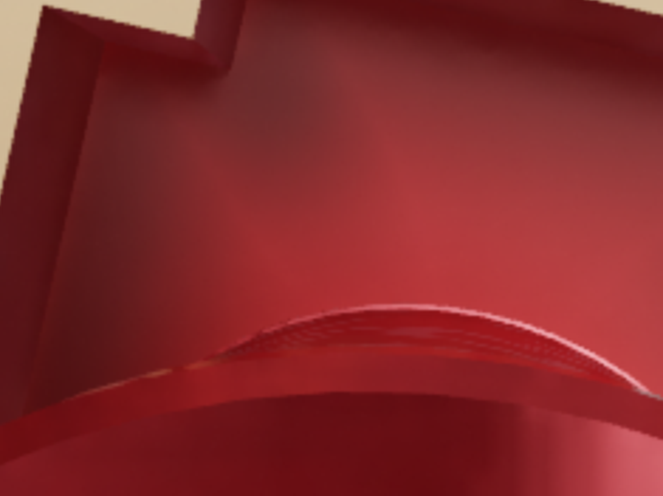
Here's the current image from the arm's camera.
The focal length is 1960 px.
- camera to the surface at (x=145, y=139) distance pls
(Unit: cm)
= 24.4
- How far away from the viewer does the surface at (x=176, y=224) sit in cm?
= 24.4
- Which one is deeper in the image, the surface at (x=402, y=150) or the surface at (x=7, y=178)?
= surface at (x=402, y=150)
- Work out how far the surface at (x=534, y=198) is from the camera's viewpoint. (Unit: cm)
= 24.2
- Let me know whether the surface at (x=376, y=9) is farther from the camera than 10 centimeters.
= yes
